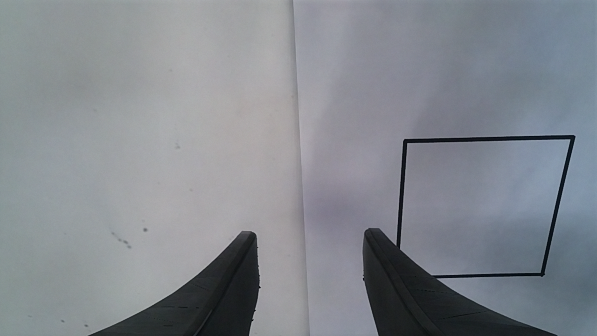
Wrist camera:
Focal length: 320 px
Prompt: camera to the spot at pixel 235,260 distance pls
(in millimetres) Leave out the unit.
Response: 97

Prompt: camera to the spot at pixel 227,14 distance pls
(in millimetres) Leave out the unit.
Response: 143

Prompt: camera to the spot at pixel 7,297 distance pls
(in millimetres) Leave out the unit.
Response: 195

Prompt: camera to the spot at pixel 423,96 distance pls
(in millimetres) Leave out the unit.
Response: 150

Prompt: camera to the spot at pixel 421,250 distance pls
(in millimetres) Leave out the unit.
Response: 176

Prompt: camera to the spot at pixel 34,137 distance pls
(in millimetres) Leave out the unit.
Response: 163

